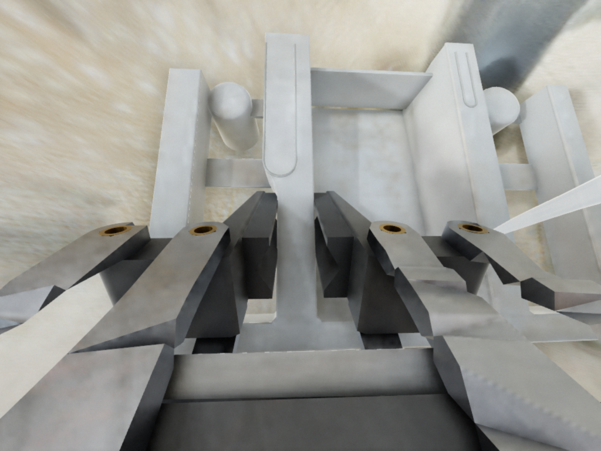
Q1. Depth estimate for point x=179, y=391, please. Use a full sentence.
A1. Point x=179, y=391 appears at a camera distance of 2.2 cm.

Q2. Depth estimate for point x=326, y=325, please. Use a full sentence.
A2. Point x=326, y=325 appears at a camera distance of 8.5 cm.

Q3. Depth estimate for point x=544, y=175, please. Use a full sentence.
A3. Point x=544, y=175 appears at a camera distance of 11.8 cm.

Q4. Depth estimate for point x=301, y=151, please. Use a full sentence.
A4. Point x=301, y=151 appears at a camera distance of 9.9 cm.

